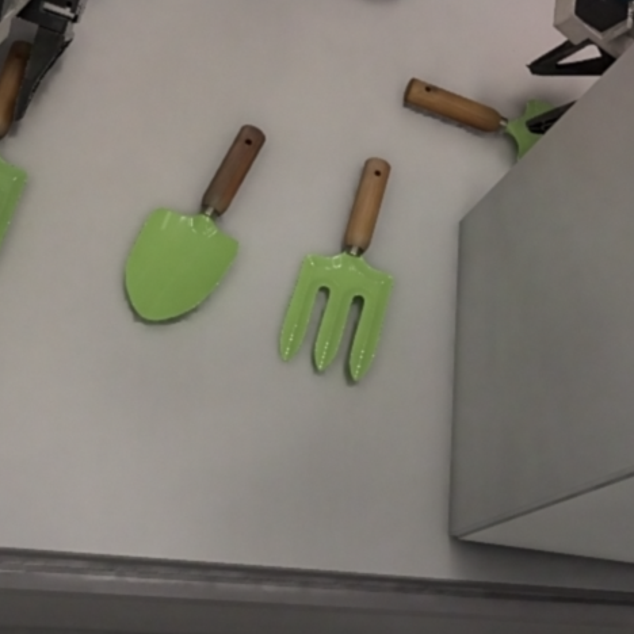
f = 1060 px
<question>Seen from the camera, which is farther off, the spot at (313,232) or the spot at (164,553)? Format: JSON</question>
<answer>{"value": "spot at (313,232)"}</answer>
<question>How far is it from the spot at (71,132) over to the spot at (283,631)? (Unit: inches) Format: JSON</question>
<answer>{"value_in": 25.5}</answer>
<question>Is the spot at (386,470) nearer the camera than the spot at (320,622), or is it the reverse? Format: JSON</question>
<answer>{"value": "spot at (386,470)"}</answer>
